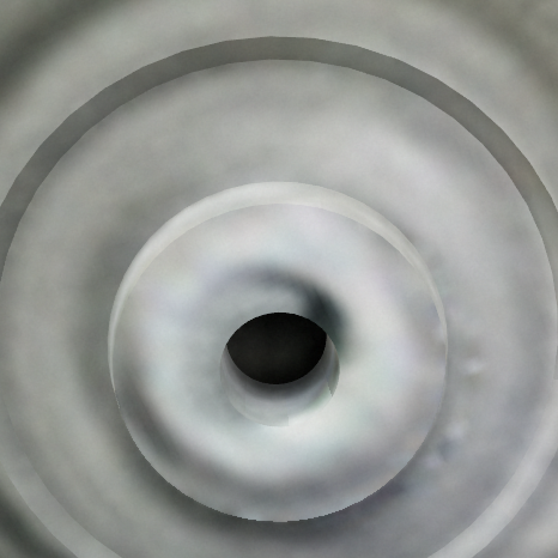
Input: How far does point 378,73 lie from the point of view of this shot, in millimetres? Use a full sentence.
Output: Seen from the camera, point 378,73 lies at a depth of 67 mm.
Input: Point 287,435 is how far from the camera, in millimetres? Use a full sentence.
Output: As far as I can tell, point 287,435 is 69 mm from the camera.
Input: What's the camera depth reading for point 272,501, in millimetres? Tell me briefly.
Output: Point 272,501 appears at a camera distance of 70 mm.
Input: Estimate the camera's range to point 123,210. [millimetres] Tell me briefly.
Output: Looking through the camera, point 123,210 is about 69 mm away.
